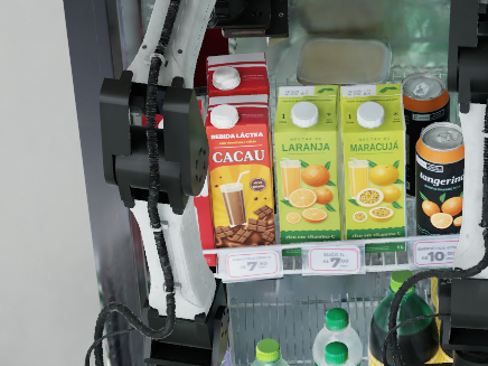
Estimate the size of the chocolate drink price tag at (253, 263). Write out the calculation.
Real size ~ 7.6 cm
Endpoints: (218, 266), (282, 262)
Apparent size = sqrt((282 - 218)**2 + (266 - 262)**2) = 64 px
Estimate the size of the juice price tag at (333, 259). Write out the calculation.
Real size ~ 7.5 cm
Endpoints: (302, 261), (364, 258)
Apparent size = sqrt((364 - 302)**2 + (261 - 258)**2) = 62 px
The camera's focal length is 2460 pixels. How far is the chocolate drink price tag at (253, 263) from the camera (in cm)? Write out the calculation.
Distance from the camera = focal length * real size / apparent size = 2460 * 7.6 / 64 = 292.1 cm
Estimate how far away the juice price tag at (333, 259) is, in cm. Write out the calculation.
Distance from the camera = focal length * real size / apparent size = 2460 * 7.5 / 62 = 297.6 cm
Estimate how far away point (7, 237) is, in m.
3.671
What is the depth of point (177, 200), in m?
2.433
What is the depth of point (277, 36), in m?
2.659
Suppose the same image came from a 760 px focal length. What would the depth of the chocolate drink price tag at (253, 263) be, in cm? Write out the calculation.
Distance from the camera = focal length * real size / apparent size = 760 * 7.6 / 64 = 90.2 cm
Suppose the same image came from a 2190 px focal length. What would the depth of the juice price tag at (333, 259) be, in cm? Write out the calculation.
Distance from the camera = focal length * real size / apparent size = 2190 * 7.5 / 62 = 264.9 cm
